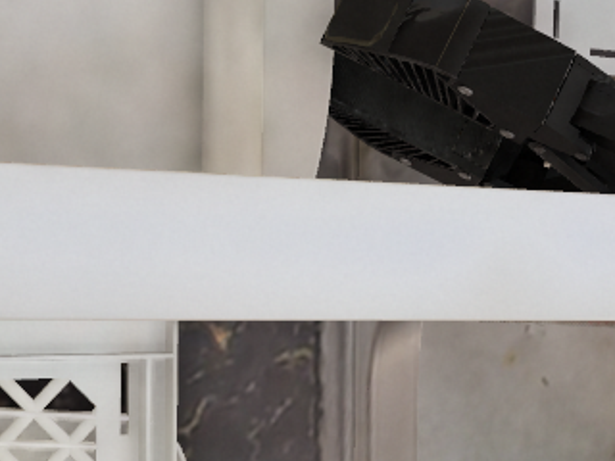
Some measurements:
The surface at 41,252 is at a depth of 20.5 cm.
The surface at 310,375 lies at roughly 56.0 cm from the camera.
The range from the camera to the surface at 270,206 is 22.3 cm.
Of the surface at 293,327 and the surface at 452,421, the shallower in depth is the surface at 293,327.
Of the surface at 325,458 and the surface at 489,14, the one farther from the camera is the surface at 325,458.
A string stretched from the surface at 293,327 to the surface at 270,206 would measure 33.6 cm.
